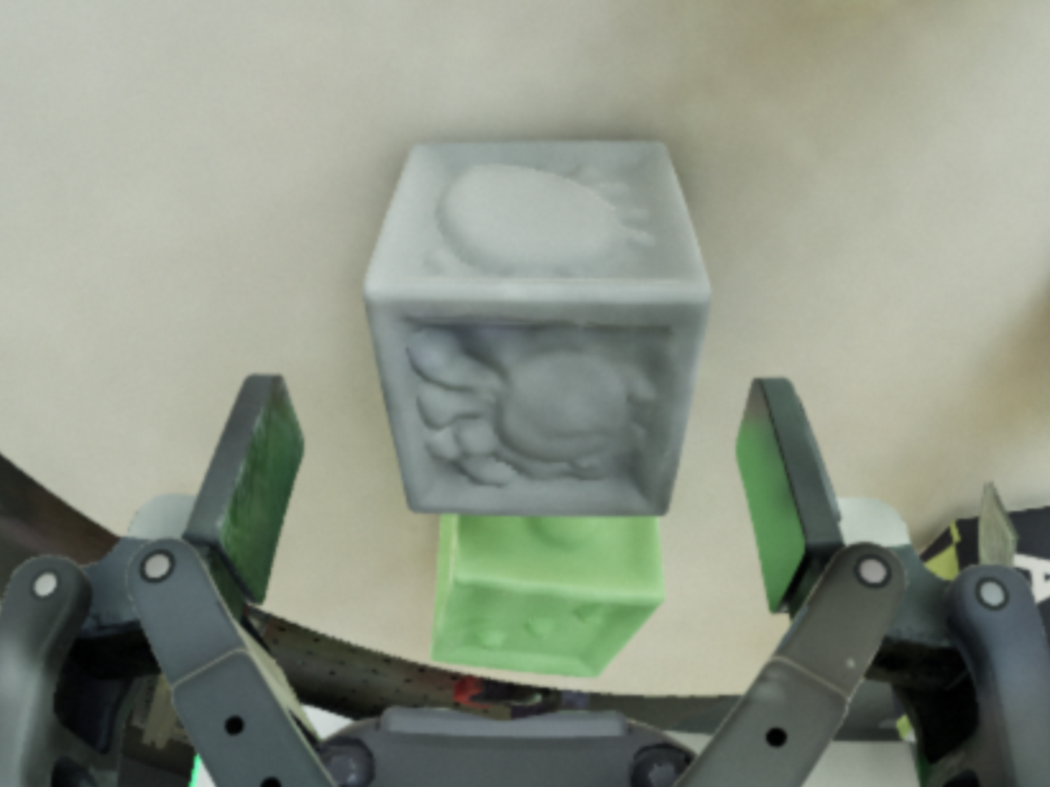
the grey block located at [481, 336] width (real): 5.3 cm.
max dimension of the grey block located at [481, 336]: 7.7 cm.
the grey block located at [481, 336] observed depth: 11.7 cm.
